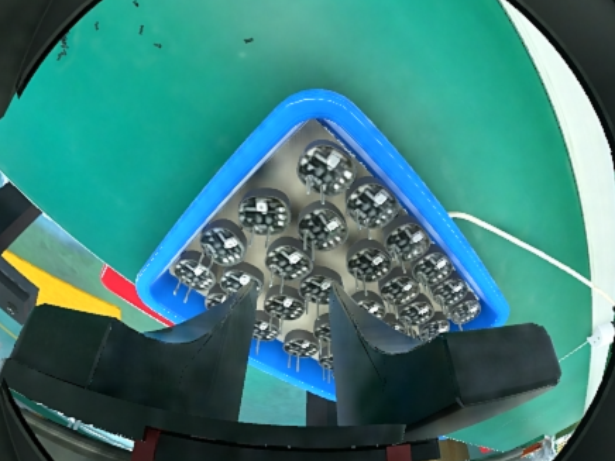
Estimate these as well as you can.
How far am I from the round grey module at pixel (305,340), measured at the fingertips (centimeters)?
=> 9.4
which way to nudge the arm for the round module at pixel (416,309), left or right
=> right
fingertips to the round module at pixel (416,309), forward component along the gripper's axis only (centimeters)?
=> 1.7
Measure the gap from the fingertips to the spot at (518,203). [centimeters]
=> 15.1
What forward distance along the approach axis separates the fingertips from the spot at (490,82) (centimeters)?
=> 5.9
In the direction the gripper is pointing, how far off is the spot at (399,50) (centimeters)?
=> 6.0
Gripper needs to go left or right to reach the spot at (399,50)?
=> right
side-to-side offset of the spot at (490,82) from fingertips
[centimeters]
=> right by 9.8
